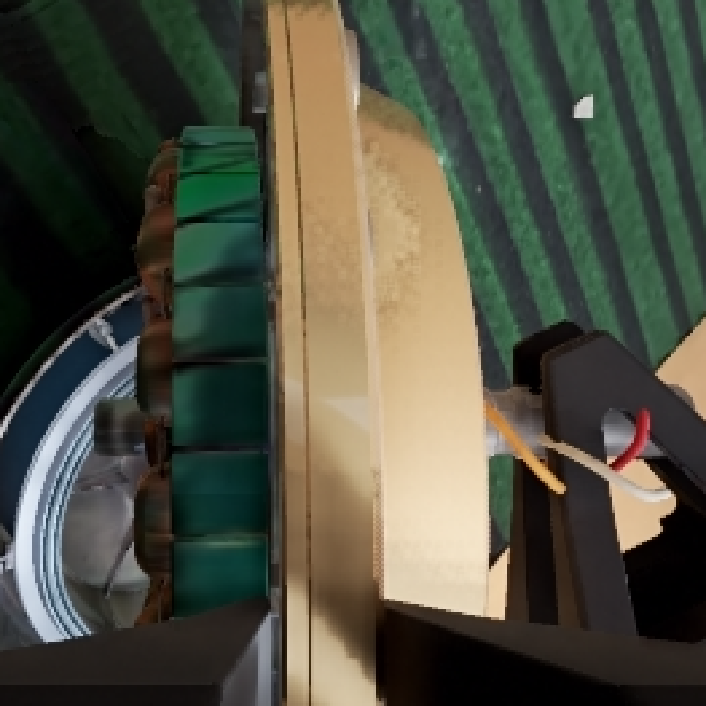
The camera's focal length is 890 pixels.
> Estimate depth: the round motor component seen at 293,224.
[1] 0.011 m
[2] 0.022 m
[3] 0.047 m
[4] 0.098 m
[4]
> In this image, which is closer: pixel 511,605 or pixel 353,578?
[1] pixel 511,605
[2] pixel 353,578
[2]
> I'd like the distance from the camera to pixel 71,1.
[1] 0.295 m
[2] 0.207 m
[1]
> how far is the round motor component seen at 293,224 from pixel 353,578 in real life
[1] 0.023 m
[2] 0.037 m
[2]
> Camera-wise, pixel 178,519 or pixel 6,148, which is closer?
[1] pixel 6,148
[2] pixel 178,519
[2]
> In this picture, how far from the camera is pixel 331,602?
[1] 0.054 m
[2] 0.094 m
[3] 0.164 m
[2]
